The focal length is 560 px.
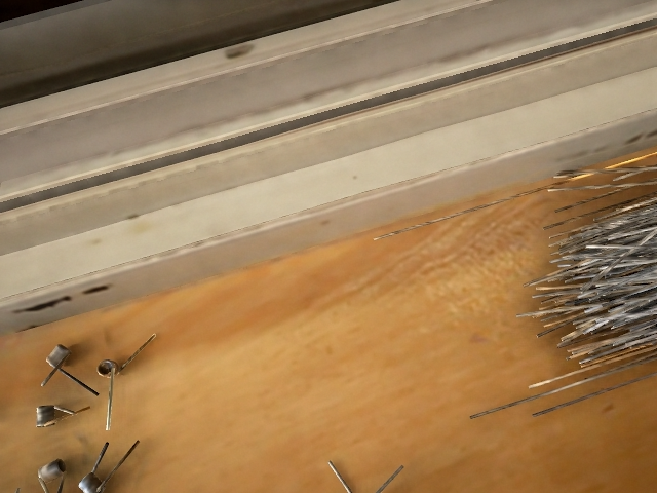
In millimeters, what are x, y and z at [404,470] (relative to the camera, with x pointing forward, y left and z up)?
(132, -18, -53)

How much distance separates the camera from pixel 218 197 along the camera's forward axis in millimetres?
155

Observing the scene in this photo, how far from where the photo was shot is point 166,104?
0.386ft

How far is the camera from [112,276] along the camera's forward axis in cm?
13.1

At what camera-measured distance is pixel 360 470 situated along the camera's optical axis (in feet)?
0.435

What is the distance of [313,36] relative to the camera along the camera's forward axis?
4.41 inches

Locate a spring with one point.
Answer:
(89, 483)

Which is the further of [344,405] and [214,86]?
[344,405]

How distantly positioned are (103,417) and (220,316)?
37 mm

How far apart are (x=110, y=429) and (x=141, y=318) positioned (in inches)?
1.09

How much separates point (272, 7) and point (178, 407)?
99mm

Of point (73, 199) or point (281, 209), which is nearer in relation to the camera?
point (73, 199)

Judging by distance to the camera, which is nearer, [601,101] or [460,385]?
[460,385]

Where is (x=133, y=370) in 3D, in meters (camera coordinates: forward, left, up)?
(0.142, 0.049, -0.031)

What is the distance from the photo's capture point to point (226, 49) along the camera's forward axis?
0.112 metres

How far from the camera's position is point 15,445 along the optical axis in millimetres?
137

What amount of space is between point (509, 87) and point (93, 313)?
124 millimetres

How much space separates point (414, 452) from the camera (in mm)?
133
